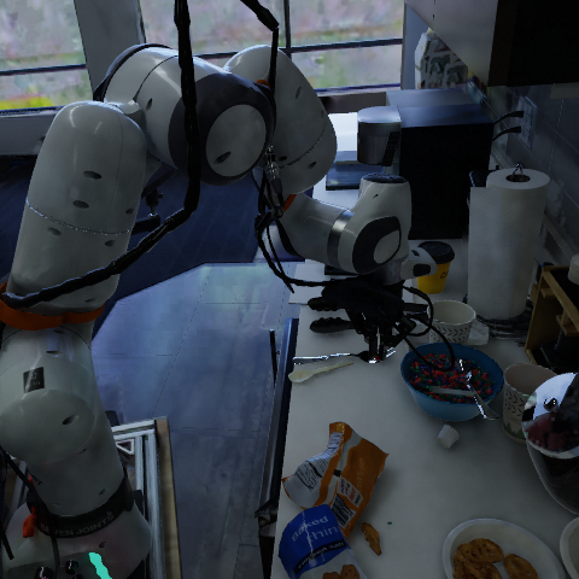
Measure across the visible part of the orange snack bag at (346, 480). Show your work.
Real size ≈ 10.7 cm
Endpoints: (311, 457), (370, 496)
Size in the image = √((370 − 311)² + (496 − 457)²) = 71 px
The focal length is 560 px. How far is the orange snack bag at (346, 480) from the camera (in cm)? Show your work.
Distance from the camera = focal length × real size ÷ size in the image = 560 × 10.7 ÷ 71 = 84.4 cm
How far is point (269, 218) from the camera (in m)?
0.690
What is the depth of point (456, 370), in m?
1.049
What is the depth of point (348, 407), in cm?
106.2
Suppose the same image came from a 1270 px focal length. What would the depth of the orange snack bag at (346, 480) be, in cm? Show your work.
Distance from the camera = focal length × real size ÷ size in the image = 1270 × 10.7 ÷ 71 = 191.4 cm
